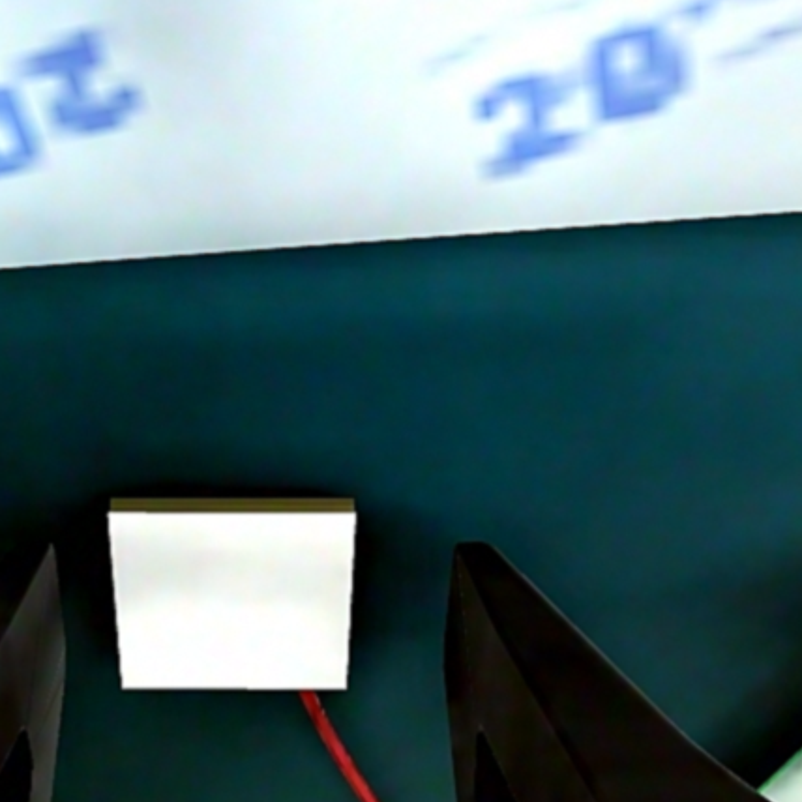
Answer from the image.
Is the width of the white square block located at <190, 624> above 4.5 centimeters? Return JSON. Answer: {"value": false}
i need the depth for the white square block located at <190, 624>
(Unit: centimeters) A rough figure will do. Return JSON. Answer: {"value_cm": 10}
